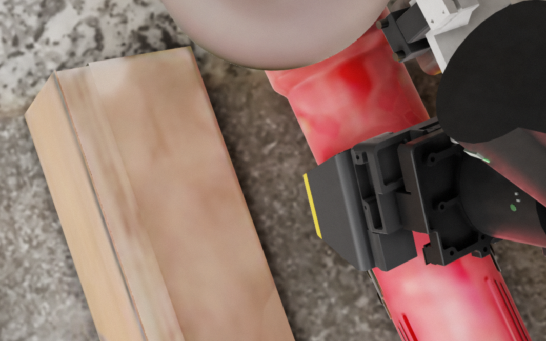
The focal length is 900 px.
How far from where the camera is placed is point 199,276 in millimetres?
498

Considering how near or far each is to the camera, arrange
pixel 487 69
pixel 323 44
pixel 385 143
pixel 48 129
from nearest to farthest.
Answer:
pixel 487 69, pixel 385 143, pixel 323 44, pixel 48 129

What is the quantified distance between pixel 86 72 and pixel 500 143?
278mm

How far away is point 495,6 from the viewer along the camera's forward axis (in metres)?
0.418

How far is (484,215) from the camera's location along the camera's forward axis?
15.78 inches

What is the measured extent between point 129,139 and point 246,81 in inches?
3.47

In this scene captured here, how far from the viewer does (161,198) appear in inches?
19.71

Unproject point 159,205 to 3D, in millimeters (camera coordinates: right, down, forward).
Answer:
(-63, 20, 499)

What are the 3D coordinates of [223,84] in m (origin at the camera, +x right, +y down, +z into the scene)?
(-0.030, -0.053, 0.551)

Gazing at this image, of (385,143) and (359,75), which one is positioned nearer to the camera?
(385,143)

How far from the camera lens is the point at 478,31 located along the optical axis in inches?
12.81

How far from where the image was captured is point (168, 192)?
0.504 m

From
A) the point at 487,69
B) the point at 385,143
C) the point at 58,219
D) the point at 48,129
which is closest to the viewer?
the point at 487,69

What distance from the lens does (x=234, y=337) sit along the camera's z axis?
497mm

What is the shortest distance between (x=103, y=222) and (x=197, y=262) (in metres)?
0.057

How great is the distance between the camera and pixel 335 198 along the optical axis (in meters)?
0.432

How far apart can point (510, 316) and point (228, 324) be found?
152 mm

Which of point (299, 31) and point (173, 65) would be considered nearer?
point (299, 31)

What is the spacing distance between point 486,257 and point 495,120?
19.0 cm

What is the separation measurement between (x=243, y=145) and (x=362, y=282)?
10.9 cm

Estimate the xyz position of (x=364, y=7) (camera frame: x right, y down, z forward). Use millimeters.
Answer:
(45, -80, 439)

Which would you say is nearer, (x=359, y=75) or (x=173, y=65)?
(x=359, y=75)

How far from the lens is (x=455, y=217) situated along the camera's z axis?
0.414 metres
